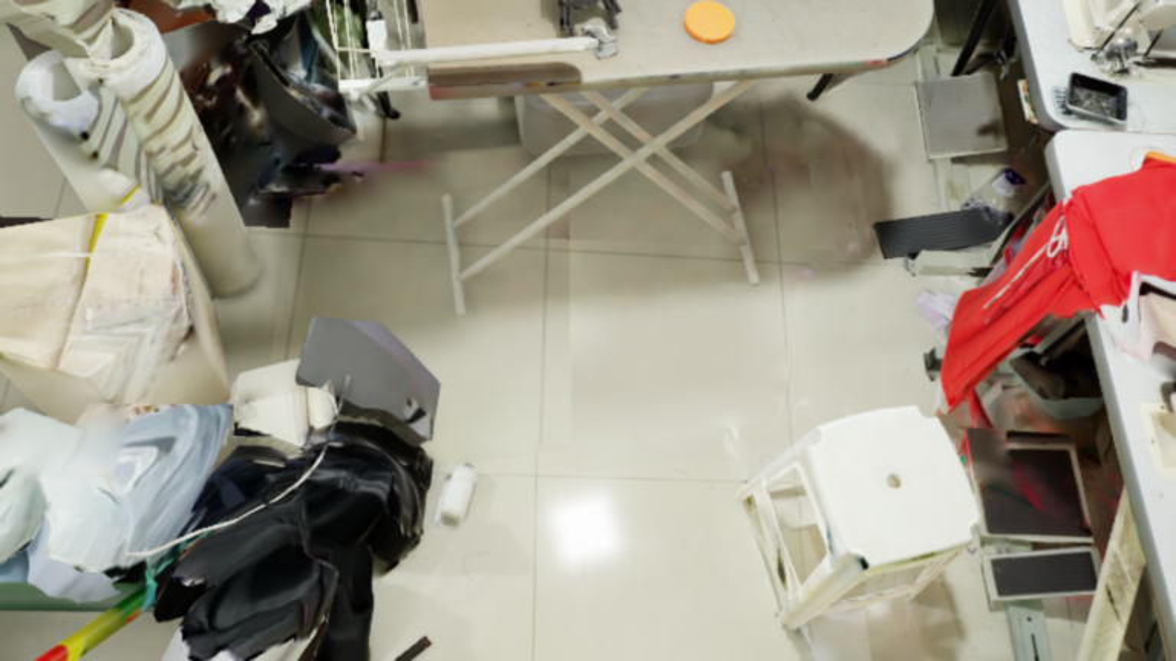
depth reading for the red drawstring trousers = 218cm.
camera depth of the pale blue bag at (x=138, y=455) = 192cm.
